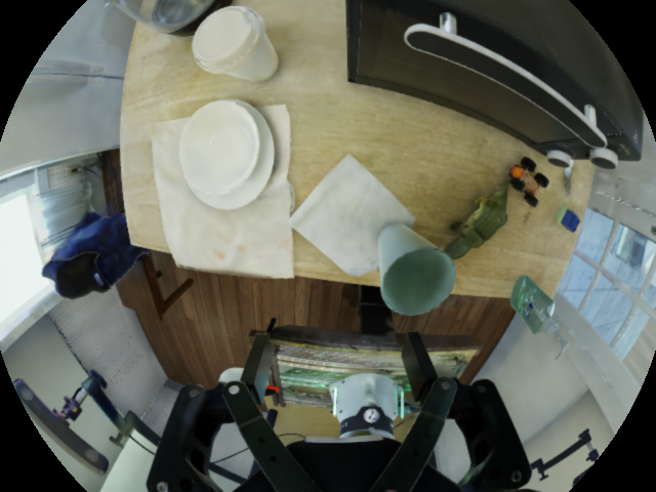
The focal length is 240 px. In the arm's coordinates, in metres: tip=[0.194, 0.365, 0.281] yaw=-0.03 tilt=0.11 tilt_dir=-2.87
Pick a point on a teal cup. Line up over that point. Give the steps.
Teal cup: pixel (402, 280)
Going straight down, the gripper lands at: (347, 222)
Offset right in the image ≈ 0.080 m
Offset up in the image ≈ -0.060 m
Image right, in the arm's axes = (cos(yaw), sin(yaw)) = (cos(-0.03), sin(-0.03)) = (1.000, -0.030)
Image up, in the arm's axes = (-sin(yaw), cos(yaw)) = (0.030, 1.000)
Move = offset right × image right + offset up × image up = 0.080 × (1.000, -0.030) + (-0.060) × (0.030, 1.000) = (0.078, -0.062) m
Goal = tip + move = (0.194, 0.365) + (0.078, -0.062) = (0.272, 0.303) m
Distance to move = √(0.078² + (-0.062)²) = 0.100 m
Lined up before moving (within 0.02 m)? 0.100 ≥ 0.02, so no
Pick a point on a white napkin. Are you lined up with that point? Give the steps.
White napkin: pixel (358, 202)
Going straight down, the gripper lands at: (347, 222)
Offset right in the image ≈ 0.015 m
Offset up in the image ≈ 0.032 m
Image right, in the arm's axes = (cos(yaw), sin(yaw)) = (cos(-0.03), sin(-0.03)) = (1.000, -0.030)
Image up, in the arm's axes = (-sin(yaw), cos(yaw)) = (0.030, 1.000)
Move = offset right × image right + offset up × image up = 0.015 × (1.000, -0.030) + 0.032 × (0.030, 1.000) = (0.016, 0.032) m
Goal = tip + move = (0.194, 0.365) + (0.016, 0.032) = (0.210, 0.397) m
Distance to move = √(0.016² + 0.032²) = 0.036 m
Lined up (within 0.02 m)? 0.036 ≥ 0.02, so no
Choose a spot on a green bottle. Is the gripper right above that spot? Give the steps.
Green bottle: pixel (533, 310)
Going straight down, the gripper lands at: (347, 222)
Offset right in the image ≈ 0.345 m
Offset up in the image ≈ -0.114 m
Image right, in the arm's axes = (cos(yaw), sin(yaw)) = (cos(-0.03), sin(-0.03)) = (1.000, -0.030)
Image up, in the arm's axes = (-sin(yaw), cos(yaw)) = (0.030, 1.000)
Move = offset right × image right + offset up × image up = 0.345 × (1.000, -0.030) + (-0.114) × (0.030, 1.000) = (0.342, -0.124) m
Goal = tip + move = (0.194, 0.365) + (0.342, -0.124) = (0.536, 0.241) m
Distance to move = √(0.342² + (-0.124)²) = 0.364 m
Lined up (within 0.02 m)? 0.364 ≥ 0.02, so no
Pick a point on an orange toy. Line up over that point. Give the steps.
Orange toy: pixel (528, 187)
Going straight down, the gripper lands at: (347, 222)
Offset right in the image ≈ 0.287 m
Offset up in the image ≈ 0.087 m
Image right, in the arm's axes = (cos(yaw), sin(yaw)) = (cos(-0.03), sin(-0.03)) = (1.000, -0.030)
Image up, in the arm's axes = (-sin(yaw), cos(yaw)) = (0.030, 1.000)
Move = offset right × image right + offset up × image up = 0.287 × (1.000, -0.030) + 0.087 × (0.030, 1.000) = (0.290, 0.078) m
Goal = tip + move = (0.194, 0.365) + (0.290, 0.078) = (0.484, 0.443) m
Distance to move = √(0.290² + 0.078²) = 0.300 m
Lined up before moving (within 0.02 m)? 0.300 ≥ 0.02, so no
